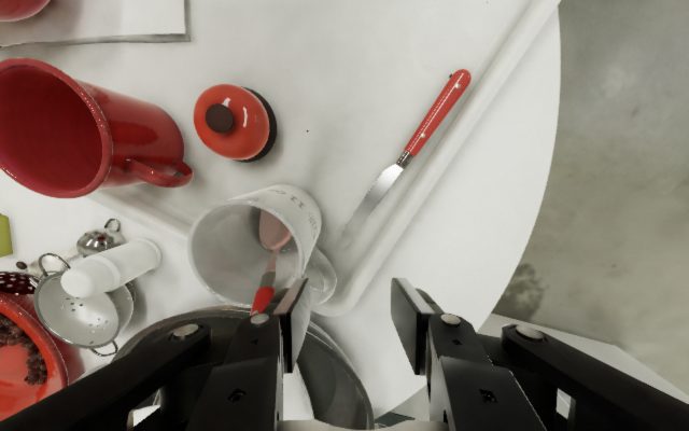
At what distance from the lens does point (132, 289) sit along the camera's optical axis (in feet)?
0.883

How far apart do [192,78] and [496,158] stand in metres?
0.317

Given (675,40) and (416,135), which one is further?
(675,40)

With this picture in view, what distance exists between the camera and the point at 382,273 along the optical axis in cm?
25.9

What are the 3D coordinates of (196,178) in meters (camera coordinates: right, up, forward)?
(-0.160, 0.040, 0.231)

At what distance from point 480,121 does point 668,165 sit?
4.656 ft

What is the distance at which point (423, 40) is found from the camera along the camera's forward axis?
19.6 cm

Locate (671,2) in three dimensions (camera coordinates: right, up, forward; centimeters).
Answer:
(118.1, 76.8, 77.2)

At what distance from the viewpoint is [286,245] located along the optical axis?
239mm

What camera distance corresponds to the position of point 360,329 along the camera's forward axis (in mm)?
280

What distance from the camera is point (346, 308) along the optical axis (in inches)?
9.30

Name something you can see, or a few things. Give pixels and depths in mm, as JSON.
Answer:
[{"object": "red-handled knife", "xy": [349, 232], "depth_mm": 239}, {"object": "white bottle", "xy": [113, 265], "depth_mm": 209}, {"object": "small steel bowl", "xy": [53, 293], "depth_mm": 245}, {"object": "red mug", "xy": [100, 127], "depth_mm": 143}]

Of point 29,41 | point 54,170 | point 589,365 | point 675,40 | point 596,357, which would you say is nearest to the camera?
point 589,365

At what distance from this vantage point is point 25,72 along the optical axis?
144 millimetres

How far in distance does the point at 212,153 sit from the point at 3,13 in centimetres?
17.6

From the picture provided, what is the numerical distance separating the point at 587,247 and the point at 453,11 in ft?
4.464

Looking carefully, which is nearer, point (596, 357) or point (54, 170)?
point (54, 170)

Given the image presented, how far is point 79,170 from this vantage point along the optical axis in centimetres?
18.9
